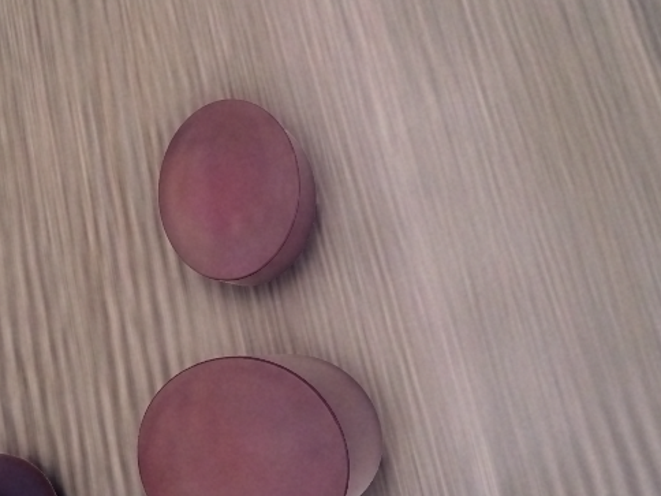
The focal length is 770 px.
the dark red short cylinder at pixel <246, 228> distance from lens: 168 mm.
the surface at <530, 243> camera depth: 171 mm.
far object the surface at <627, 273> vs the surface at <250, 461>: The surface at <627, 273>.
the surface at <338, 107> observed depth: 185 mm.
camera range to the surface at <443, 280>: 174 mm.
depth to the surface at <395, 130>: 181 mm.
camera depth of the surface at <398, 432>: 172 mm.
